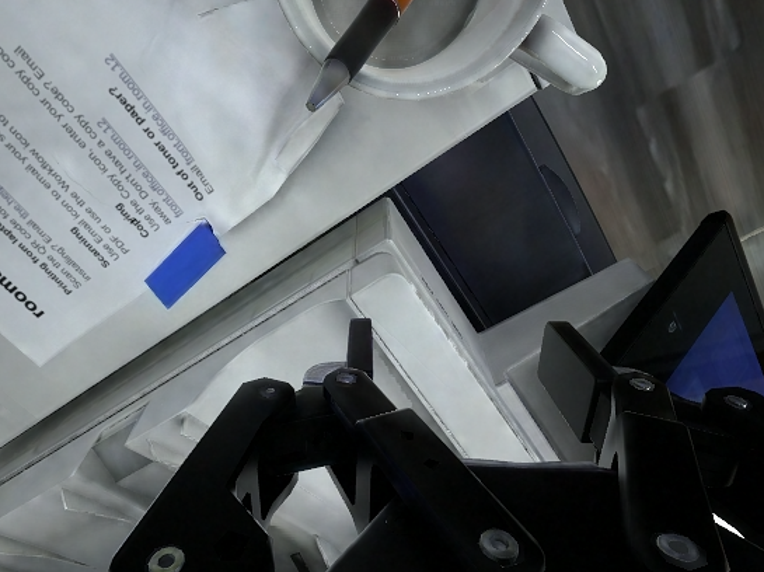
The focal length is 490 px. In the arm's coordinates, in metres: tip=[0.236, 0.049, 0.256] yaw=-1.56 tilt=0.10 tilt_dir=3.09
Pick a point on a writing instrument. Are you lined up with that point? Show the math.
Writing instrument: at (362, 38)
Where the gripper would land: (399, 164)
Error right in the image ≈ -0.033 m
Error up in the image ≈ 0.091 m
Image right, in the arm's axes = (cos(yaw), sin(yaw)) = (cos(-1.56), sin(-1.56)) = (0.011, -1.000)
Image up, in the arm's axes = (-sin(yaw), cos(yaw)) = (1.000, 0.011)
Move = error right × image right + error up × image up = -0.033 × (0.011, -1.000) + 0.091 × (1.000, 0.011) = (0.091, 0.034) m
New position = tip + move = (0.236, 0.049) + (0.091, 0.034) = (0.327, 0.083) m
Distance to move = √(0.091² + 0.034²) = 0.097 m
Lined up (within 0.02 m)? 0.097 ≥ 0.02, so no
